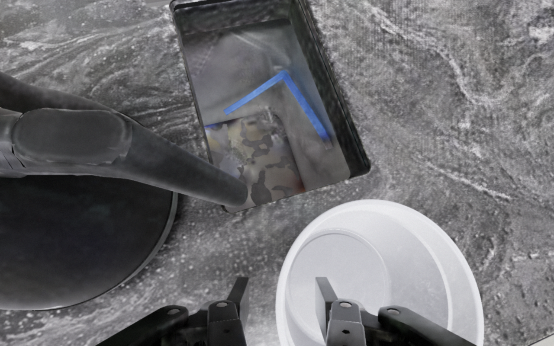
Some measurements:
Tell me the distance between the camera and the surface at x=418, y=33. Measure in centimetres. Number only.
29.4
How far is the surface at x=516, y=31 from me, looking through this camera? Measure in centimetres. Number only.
31.0
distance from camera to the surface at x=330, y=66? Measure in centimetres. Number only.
27.3
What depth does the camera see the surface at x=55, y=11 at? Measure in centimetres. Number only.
25.4
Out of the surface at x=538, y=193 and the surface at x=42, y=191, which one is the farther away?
surface at x=538, y=193
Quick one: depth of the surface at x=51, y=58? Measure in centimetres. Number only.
24.1
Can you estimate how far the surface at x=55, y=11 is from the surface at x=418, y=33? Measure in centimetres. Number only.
38.1
